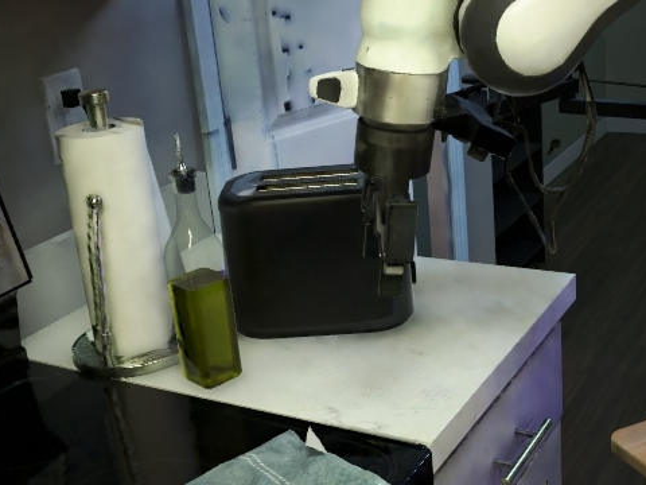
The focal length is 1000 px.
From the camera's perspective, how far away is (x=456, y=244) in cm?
267.2

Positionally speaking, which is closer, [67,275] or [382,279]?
[382,279]

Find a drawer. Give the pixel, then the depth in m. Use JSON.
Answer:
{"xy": [551, 450], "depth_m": 1.445}

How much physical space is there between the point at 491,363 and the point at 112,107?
713 millimetres

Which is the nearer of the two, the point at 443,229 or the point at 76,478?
the point at 76,478

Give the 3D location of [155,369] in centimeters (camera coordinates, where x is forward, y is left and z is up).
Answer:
(124.4, 20.7, -15.7)

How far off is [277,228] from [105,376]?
281 mm

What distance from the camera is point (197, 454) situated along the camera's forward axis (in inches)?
41.57

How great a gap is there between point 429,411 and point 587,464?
1633mm

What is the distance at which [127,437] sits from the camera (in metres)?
1.103

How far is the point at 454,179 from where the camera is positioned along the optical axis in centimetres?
261.6

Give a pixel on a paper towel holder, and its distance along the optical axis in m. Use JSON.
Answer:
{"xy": [111, 368], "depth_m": 1.237}

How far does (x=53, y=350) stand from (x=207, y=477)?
0.425 m

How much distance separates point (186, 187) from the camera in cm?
112.8

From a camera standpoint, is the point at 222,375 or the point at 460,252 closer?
the point at 222,375

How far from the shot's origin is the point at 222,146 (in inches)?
68.77

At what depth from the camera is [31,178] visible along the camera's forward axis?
4.603ft

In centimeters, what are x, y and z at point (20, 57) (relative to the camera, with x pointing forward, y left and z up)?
(136.6, 41.0, 25.1)

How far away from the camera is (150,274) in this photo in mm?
1246

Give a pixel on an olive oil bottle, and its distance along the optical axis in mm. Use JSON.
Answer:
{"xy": [185, 263], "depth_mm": 1135}
